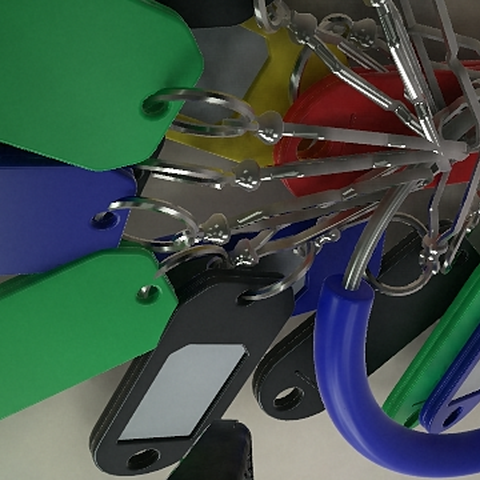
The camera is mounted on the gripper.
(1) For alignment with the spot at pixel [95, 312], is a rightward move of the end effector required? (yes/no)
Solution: No.
